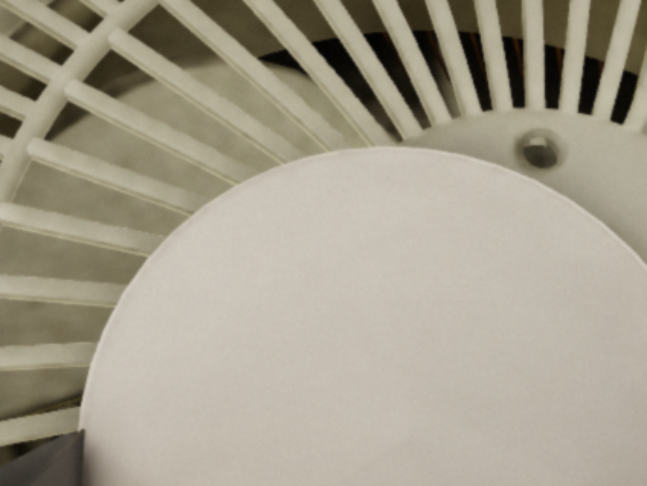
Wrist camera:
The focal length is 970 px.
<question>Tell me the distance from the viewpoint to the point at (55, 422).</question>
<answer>~10.9 cm.</answer>
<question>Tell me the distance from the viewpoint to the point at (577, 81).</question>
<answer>~12.6 cm.</answer>
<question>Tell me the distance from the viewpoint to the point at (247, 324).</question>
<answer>~8.6 cm.</answer>
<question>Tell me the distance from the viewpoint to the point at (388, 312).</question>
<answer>~8.6 cm.</answer>
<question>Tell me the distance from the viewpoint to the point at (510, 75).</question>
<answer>~25.2 cm.</answer>
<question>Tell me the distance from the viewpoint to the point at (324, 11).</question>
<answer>~13.0 cm.</answer>
